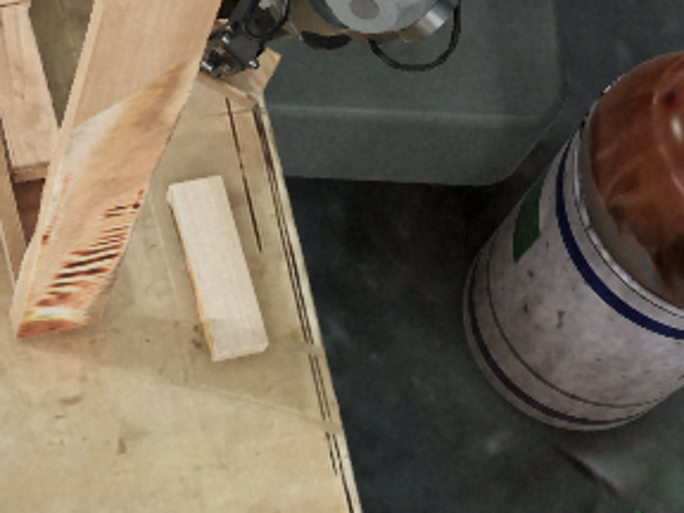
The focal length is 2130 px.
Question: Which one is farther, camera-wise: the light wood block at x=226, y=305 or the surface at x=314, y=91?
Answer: The surface at x=314, y=91.

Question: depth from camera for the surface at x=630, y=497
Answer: Approximately 269 centimeters.

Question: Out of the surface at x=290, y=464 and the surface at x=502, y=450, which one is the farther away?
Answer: The surface at x=502, y=450.

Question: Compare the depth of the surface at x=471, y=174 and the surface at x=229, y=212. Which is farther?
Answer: The surface at x=471, y=174.

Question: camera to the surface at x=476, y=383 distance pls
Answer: Approximately 270 centimeters.

